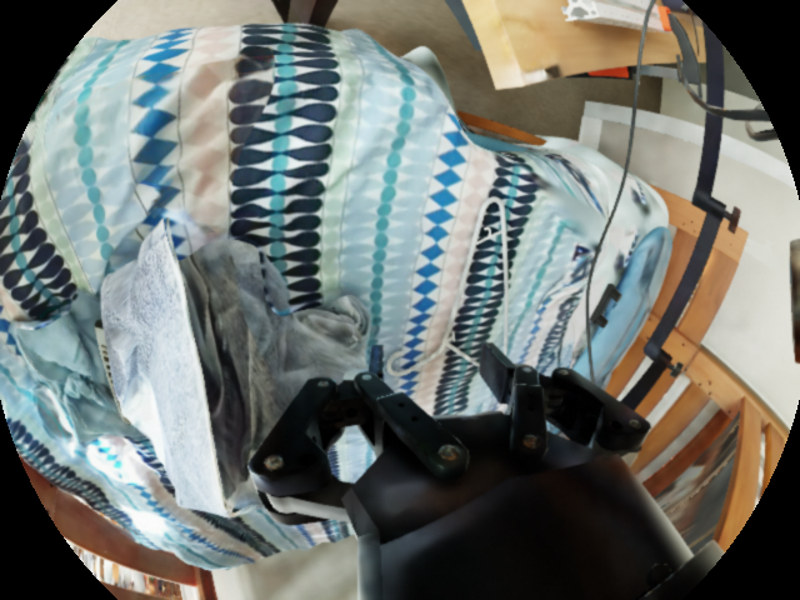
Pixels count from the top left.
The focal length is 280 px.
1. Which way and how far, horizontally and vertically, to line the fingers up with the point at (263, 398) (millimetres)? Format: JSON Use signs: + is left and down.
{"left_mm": 142, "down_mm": 67}
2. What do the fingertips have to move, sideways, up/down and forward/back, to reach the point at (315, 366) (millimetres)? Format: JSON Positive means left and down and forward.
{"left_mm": 105, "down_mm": 67, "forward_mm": 117}
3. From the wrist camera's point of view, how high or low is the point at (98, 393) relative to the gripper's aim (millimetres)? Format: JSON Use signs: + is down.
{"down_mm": 96}
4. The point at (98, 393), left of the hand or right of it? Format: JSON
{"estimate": "left"}
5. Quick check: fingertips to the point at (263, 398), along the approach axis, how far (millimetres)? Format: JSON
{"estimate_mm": 51}
